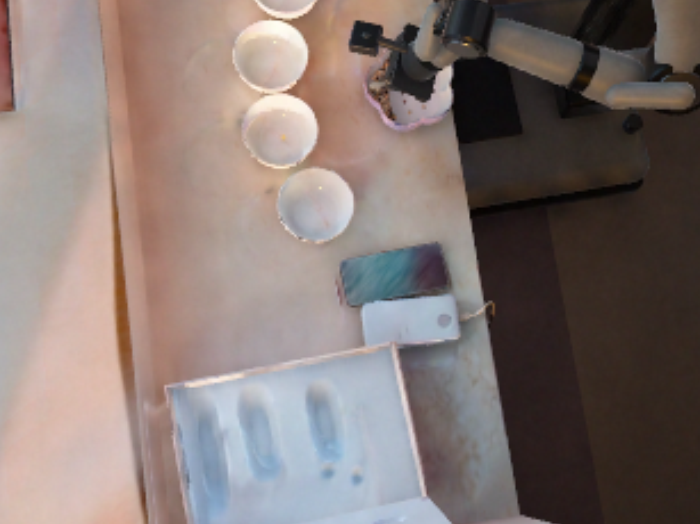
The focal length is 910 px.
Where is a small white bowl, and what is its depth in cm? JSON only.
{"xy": [263, 135], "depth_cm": 146.9}
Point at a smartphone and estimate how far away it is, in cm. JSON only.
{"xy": [425, 276], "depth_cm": 143.2}
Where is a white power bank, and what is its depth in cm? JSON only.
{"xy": [404, 329], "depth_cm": 139.4}
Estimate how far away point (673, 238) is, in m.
2.257
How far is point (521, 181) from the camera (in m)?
2.058
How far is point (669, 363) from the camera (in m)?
2.194
